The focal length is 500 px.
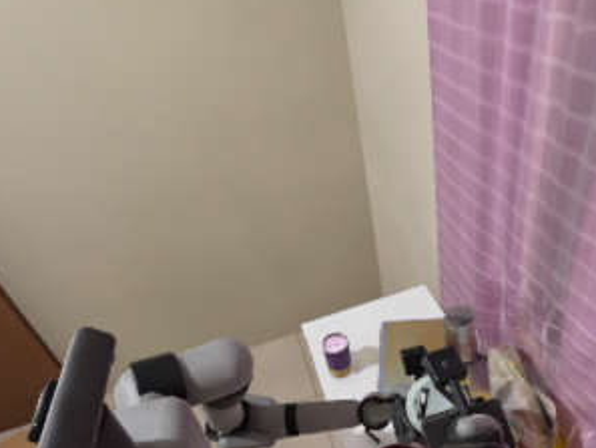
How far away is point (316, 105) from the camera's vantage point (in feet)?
6.070

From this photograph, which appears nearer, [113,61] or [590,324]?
[590,324]

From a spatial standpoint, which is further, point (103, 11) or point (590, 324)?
point (103, 11)

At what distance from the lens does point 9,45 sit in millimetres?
1553

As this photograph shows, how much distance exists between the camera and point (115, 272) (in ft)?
6.624

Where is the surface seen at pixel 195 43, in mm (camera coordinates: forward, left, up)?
(1660, 324, 570)

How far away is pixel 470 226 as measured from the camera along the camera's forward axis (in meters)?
0.966

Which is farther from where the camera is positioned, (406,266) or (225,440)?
(406,266)

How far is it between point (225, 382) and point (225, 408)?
0.092 meters

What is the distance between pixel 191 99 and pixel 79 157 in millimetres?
436

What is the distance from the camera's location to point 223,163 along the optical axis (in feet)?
6.188

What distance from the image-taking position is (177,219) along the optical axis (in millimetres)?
1962

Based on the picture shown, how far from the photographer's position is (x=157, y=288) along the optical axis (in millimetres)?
2102

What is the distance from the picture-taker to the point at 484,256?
3.124 ft

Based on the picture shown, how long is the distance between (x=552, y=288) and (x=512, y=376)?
0.256 meters

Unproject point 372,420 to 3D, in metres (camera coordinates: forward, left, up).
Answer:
(0.882, -0.137, -0.362)

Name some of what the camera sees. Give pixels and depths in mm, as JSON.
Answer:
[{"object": "zip pouch", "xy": [526, 416], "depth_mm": 836}]

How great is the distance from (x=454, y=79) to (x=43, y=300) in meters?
1.810
